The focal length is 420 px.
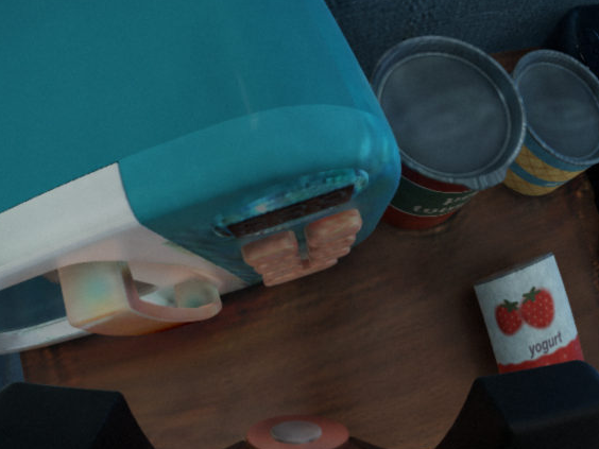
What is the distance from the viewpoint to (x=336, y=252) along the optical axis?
0.168 metres

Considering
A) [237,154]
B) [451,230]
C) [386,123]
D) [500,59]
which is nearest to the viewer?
[237,154]

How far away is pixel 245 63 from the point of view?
0.263ft

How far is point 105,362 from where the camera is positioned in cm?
21.4

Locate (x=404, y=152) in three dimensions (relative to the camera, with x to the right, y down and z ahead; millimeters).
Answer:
(40, -27, 154)

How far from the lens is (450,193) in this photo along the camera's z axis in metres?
0.158

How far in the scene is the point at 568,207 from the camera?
0.223 metres

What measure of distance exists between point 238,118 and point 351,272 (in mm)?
156

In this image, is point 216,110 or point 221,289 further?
point 221,289

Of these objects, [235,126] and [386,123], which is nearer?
[235,126]

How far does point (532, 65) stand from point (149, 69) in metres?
0.199

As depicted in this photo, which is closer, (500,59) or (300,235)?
(300,235)

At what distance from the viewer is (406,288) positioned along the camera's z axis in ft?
0.713

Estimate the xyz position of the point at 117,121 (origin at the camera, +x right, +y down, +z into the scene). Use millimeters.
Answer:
(-36, -21, 77)

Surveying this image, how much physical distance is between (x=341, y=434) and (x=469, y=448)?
0.102 m

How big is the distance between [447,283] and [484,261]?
2.6 cm

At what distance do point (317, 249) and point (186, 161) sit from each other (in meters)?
0.079

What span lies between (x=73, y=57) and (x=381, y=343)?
0.190 m

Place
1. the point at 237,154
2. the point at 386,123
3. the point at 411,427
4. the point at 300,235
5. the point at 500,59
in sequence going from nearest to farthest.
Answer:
the point at 237,154 < the point at 386,123 < the point at 300,235 < the point at 411,427 < the point at 500,59

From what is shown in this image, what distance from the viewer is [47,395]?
4.4 cm

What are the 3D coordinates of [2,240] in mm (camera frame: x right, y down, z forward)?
(-63, 3, 73)

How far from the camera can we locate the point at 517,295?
17.3 centimetres

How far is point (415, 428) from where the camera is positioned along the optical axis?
20.0cm
